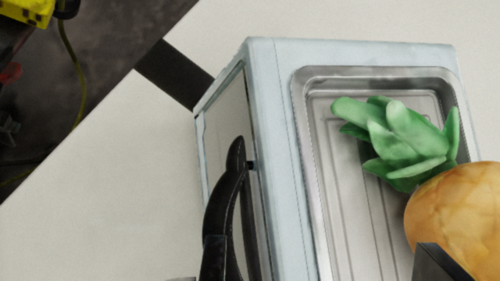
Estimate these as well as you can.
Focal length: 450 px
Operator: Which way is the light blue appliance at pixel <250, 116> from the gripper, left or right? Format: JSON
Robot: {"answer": "left"}
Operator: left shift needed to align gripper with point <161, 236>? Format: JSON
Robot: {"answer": true}
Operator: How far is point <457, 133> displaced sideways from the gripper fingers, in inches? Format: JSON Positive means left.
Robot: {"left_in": -4.3}
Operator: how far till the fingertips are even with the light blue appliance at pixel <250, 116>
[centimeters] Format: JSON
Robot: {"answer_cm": 14.8}
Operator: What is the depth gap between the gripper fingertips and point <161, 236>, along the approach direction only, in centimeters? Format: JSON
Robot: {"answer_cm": 26.9}
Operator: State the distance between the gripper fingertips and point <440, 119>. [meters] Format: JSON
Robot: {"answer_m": 0.232}
